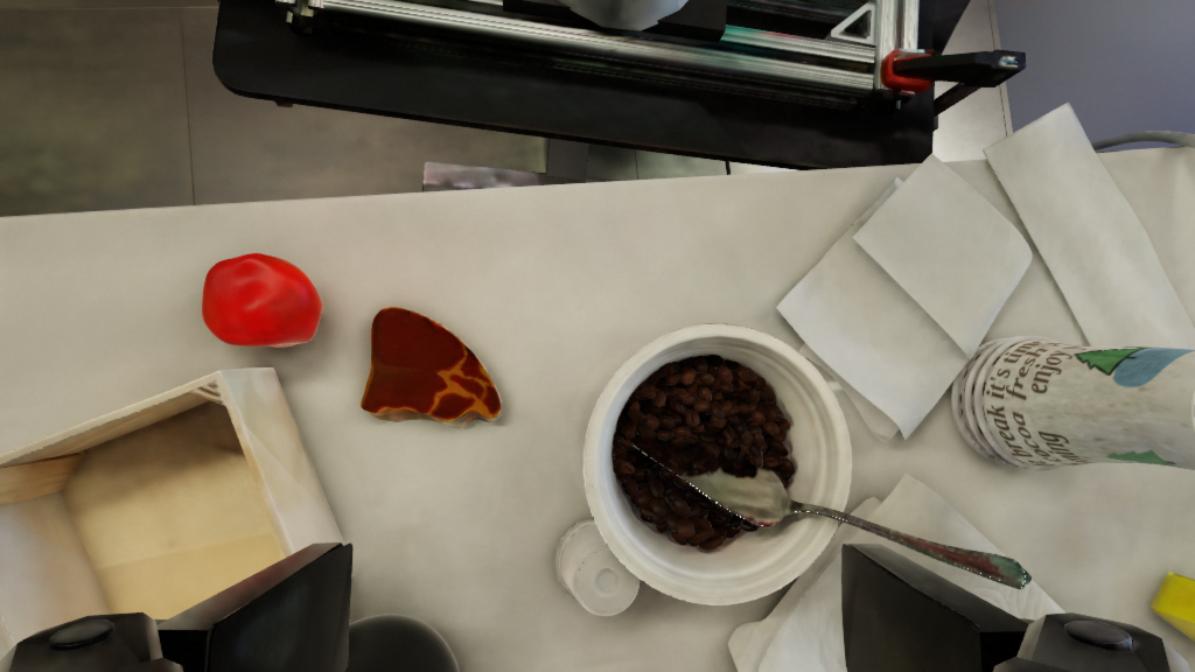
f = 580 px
Going straight from the folded paper towel near (927, 285) to the white cable near (1150, 137) covers 25.9 centimetres.
For the folded paper towel near (927, 285), the width is 15.7 centimetres.
Comparing the white bowl near (803, 534) with the paper towel near (1117, 253), the nearer to the camera is the white bowl.
Comparing the toy steak near (418, 361) with the white cable near (1150, 137), the nearer to the camera is the toy steak.
From the image, the width of the toy steak near (418, 361) is estimated at 7.2 centimetres.
